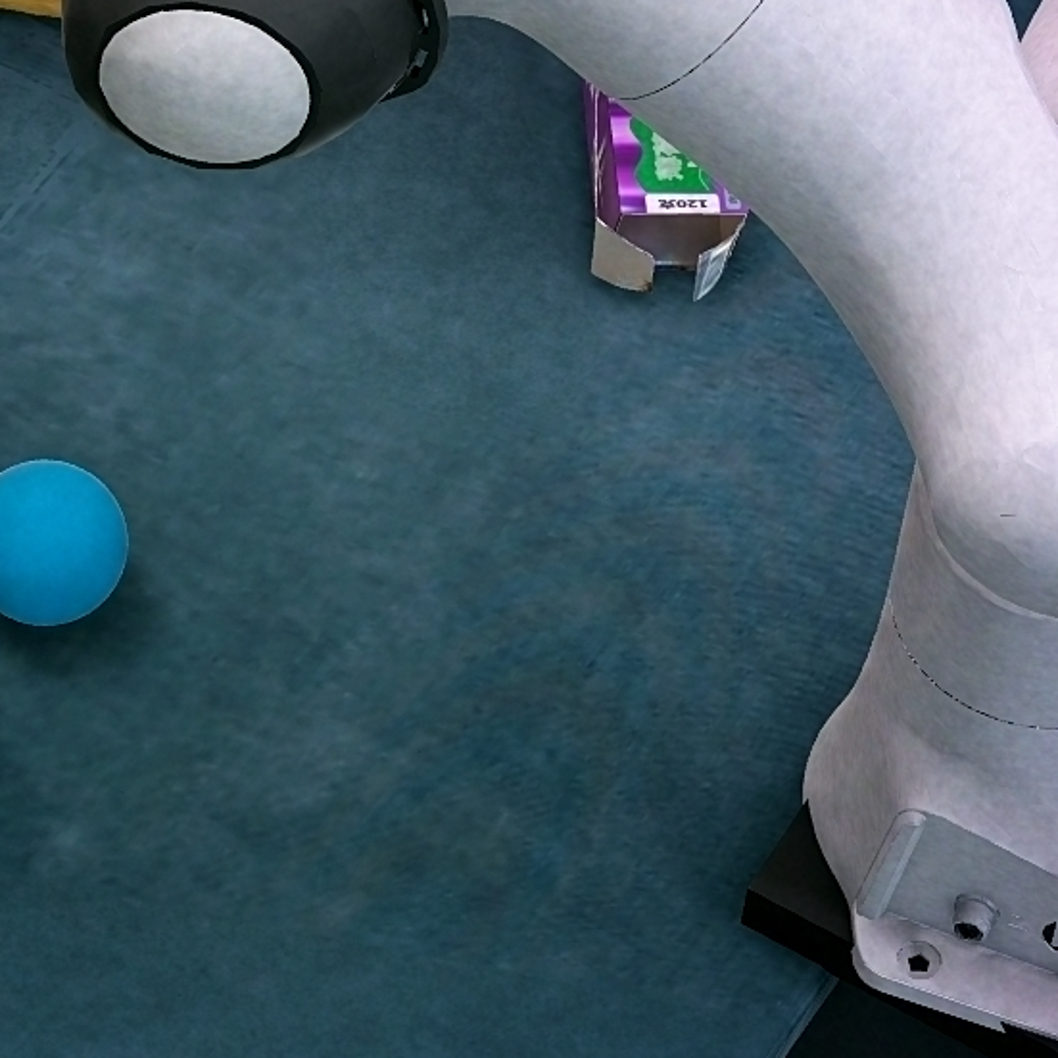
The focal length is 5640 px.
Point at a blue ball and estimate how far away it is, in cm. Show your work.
Location: (48, 529)
Endpoints: (45, 460), (45, 625)
Size in the image = 625 - 460 = 165 px
Physical size ≈ 6.4 cm
Depth = focal length * physical size / size in the image = 5640 * 6.4 / 165 = 218.8 cm
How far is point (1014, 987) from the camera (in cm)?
211.5
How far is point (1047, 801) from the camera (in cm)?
205.1
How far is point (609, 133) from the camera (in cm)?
233.0
